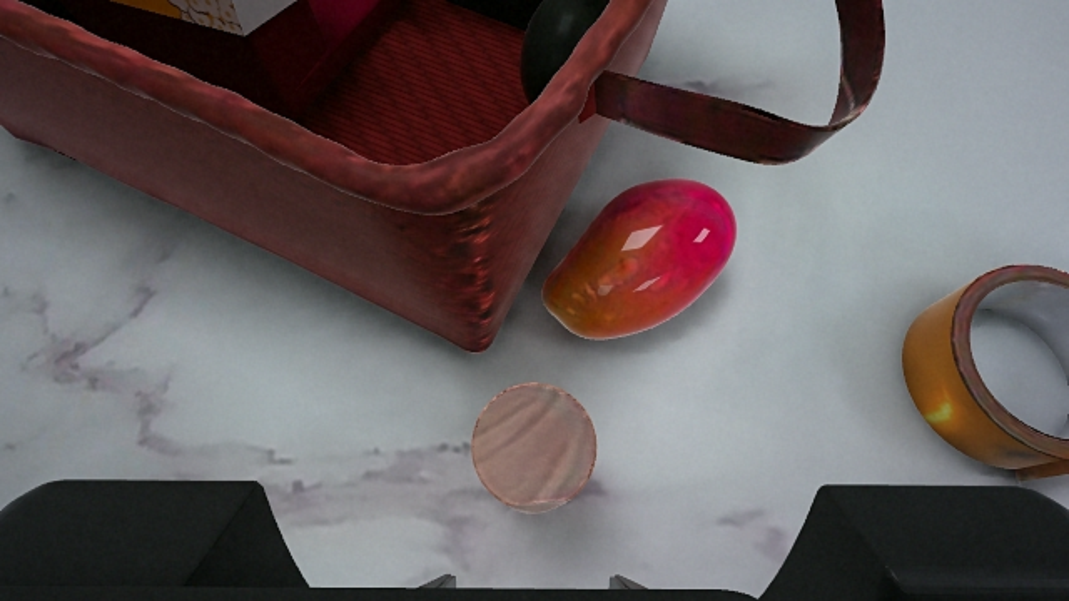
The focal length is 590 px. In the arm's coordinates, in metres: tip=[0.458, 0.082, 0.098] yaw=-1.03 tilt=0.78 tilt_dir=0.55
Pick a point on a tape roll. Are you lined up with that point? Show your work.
Tape roll: at (957, 388)
Where the gripper would land if lowered straight down: (533, 557)
Error right in the picture: about 0.198 m
Error up in the picture: about 0.076 m
Picture right, in the arm's axes = (cos(yaw), sin(yaw)) = (cos(-1.03), sin(-1.03)) = (0.515, -0.857)
Picture up, in the arm's axes = (-sin(yaw), cos(yaw)) = (0.857, 0.515)
Move = error right * picture right + error up * picture up = 0.198 * (0.515, -0.857) + 0.076 * (0.857, 0.515) = (0.167, -0.131) m
New position = tip + move = (0.458, 0.082) + (0.167, -0.131) = (0.625, -0.049) m
Distance to move = sqrt(0.167^2 + (-0.131)^2) = 0.212 m
Lined up (within 0.02 m)? 0.212 >= 0.02, so no
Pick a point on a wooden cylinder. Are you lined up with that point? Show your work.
Wooden cylinder: at (510, 453)
Where the gripper would land if lowered straight down: (533, 557)
Error right in the picture: about -0.009 m
Error up in the picture: about 0.038 m
Picture right, in the arm's axes = (cos(yaw), sin(yaw)) = (cos(-1.03), sin(-1.03)) = (0.515, -0.857)
Picture up, in the arm's axes = (-sin(yaw), cos(yaw)) = (0.857, 0.515)
Move = error right * picture right + error up * picture up = -0.009 * (0.515, -0.857) + 0.038 * (0.857, 0.515) = (0.028, 0.027) m
New position = tip + move = (0.458, 0.082) + (0.028, 0.027) = (0.486, 0.109) m
Distance to move = sqrt(0.028^2 + 0.027^2) = 0.039 m
Lined up (within 0.02 m)? 0.039 >= 0.02, so no
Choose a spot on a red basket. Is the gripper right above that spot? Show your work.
Red basket: at (395, 144)
Where the gripper would land if lowered straight down: (533, 557)
Error right in the picture: about -0.086 m
Error up in the picture: about 0.231 m
Picture right, in the arm's axes = (cos(yaw), sin(yaw)) = (cos(-1.03), sin(-1.03)) = (0.515, -0.857)
Picture up, in the arm's axes = (-sin(yaw), cos(yaw)) = (0.857, 0.515)
Move = error right * picture right + error up * picture up = -0.086 * (0.515, -0.857) + 0.231 * (0.857, 0.515) = (0.154, 0.193) m
New position = tip + move = (0.458, 0.082) + (0.154, 0.193) = (0.612, 0.275) m
Distance to move = sqrt(0.154^2 + 0.193^2) = 0.247 m
Lined up (within 0.02 m)? 0.247 >= 0.02, so no
